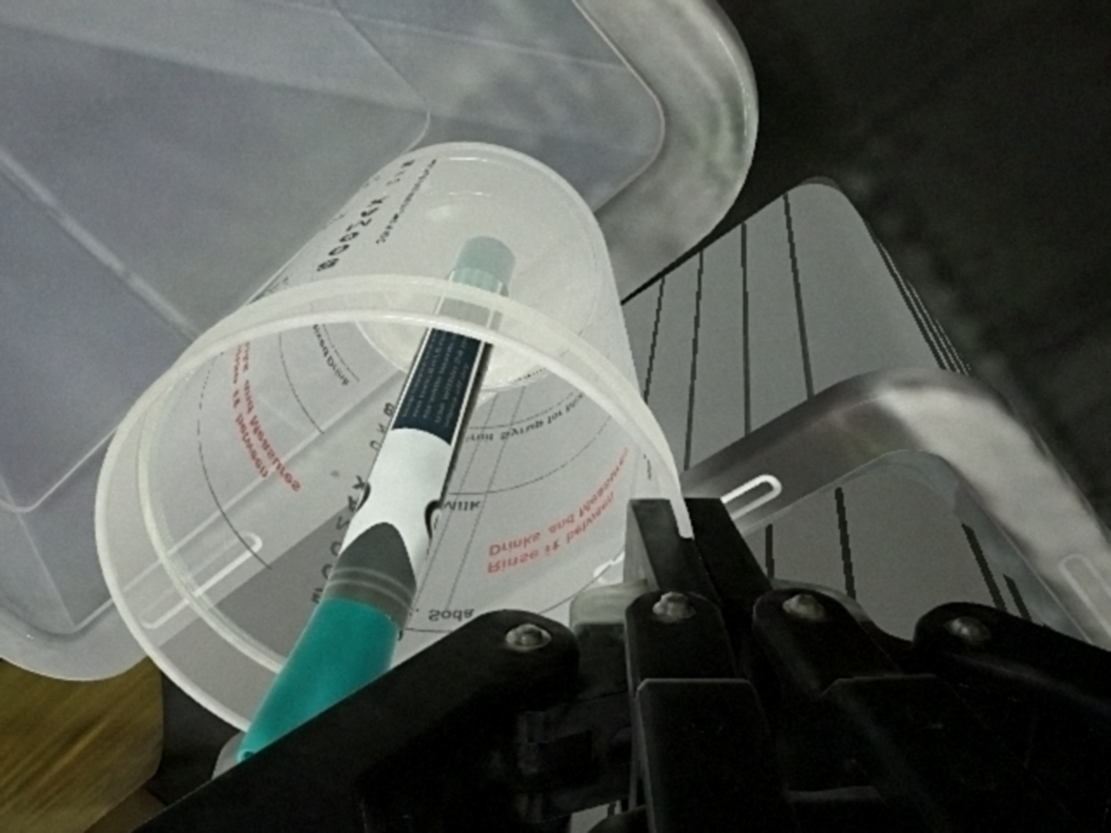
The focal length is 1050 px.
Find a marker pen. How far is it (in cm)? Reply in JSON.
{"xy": [441, 398], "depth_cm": 21.0}
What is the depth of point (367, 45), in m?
0.333
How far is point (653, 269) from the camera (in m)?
0.359
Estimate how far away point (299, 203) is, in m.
0.368
